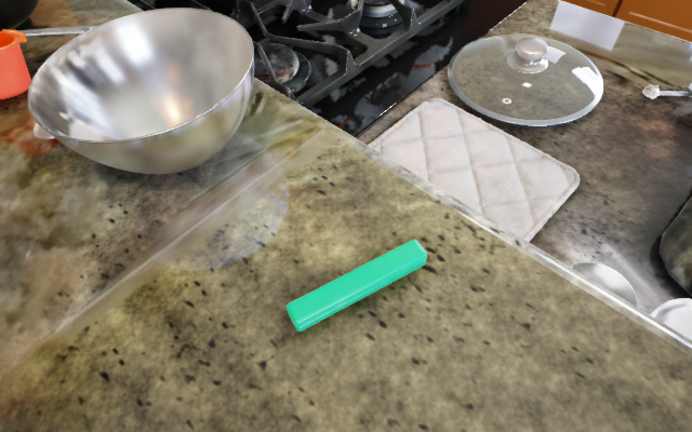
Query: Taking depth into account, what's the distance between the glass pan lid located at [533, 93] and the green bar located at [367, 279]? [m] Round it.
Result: 0.42 m
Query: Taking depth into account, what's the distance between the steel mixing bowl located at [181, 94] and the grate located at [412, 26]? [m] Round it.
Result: 0.41 m
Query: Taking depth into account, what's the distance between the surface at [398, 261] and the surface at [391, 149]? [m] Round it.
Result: 0.30 m
